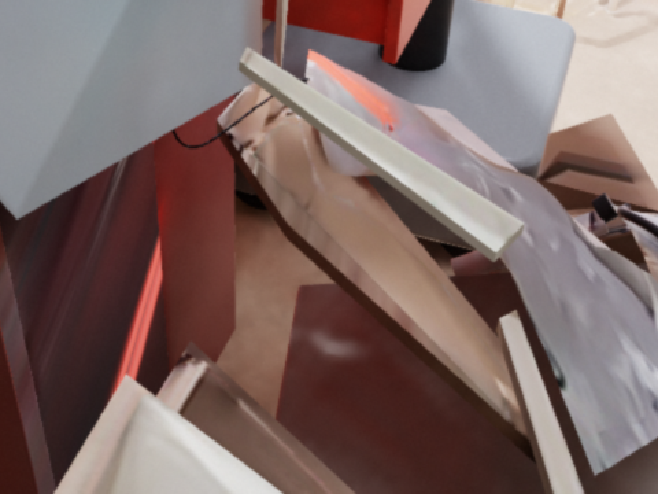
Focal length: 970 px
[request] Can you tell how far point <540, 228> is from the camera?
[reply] 103.2 centimetres
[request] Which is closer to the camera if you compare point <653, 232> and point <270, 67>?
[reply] Point <270, 67>
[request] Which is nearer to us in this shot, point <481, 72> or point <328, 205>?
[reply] Point <328, 205>
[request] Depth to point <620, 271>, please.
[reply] 102.6 centimetres
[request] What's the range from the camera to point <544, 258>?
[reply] 100.1 centimetres
